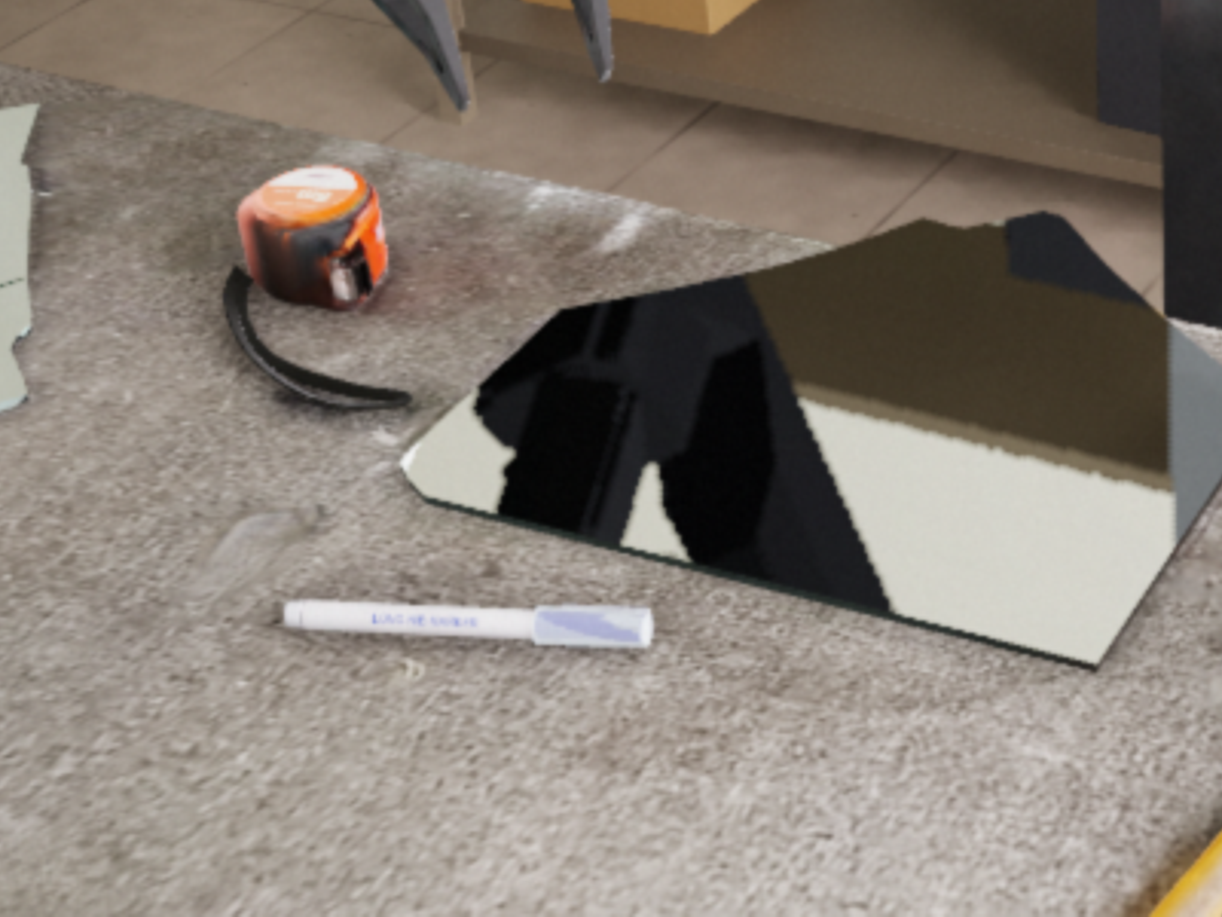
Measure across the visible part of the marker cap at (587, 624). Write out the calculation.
Actual size ≈ 4.3 cm
Edges: (532, 623), (650, 627)
Size in the image = √((650 − 532)² + (627 − 623)²) = 118 px
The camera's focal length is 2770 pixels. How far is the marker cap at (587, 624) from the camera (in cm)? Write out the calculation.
Depth = focal length × actual size ÷ size in the image = 2770 × 4.3 ÷ 118 = 100.9 cm
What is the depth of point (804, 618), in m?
0.988
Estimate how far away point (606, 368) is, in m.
1.138
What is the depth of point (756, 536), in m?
1.027
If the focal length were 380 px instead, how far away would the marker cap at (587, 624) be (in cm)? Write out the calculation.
Depth = focal length × actual size ÷ size in the image = 380 × 4.3 ÷ 118 = 13.8 cm
